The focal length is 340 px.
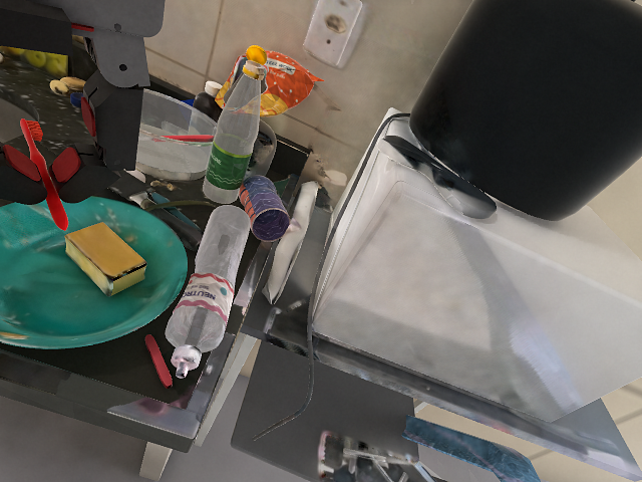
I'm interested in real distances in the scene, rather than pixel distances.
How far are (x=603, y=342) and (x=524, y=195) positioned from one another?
23.4 cm

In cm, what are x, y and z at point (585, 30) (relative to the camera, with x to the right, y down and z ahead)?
(27.4, -21.8, 35.3)

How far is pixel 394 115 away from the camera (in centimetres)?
59.0

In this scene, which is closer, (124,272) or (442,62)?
(124,272)

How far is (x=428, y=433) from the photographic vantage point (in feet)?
2.83

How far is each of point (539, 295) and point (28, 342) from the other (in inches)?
21.74

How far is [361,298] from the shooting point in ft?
1.57

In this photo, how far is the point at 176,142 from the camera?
53.9 cm

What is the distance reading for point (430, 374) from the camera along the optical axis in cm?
56.1

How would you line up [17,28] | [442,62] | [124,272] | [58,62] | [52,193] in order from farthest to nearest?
[58,62], [442,62], [124,272], [52,193], [17,28]

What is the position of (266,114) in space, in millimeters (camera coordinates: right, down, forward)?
(-92, -212, 574)

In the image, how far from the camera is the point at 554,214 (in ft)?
1.55

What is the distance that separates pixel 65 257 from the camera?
411 mm

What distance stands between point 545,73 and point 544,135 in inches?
2.62

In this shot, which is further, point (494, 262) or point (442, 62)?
point (442, 62)

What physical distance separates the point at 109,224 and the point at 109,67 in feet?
0.78

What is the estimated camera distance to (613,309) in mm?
432
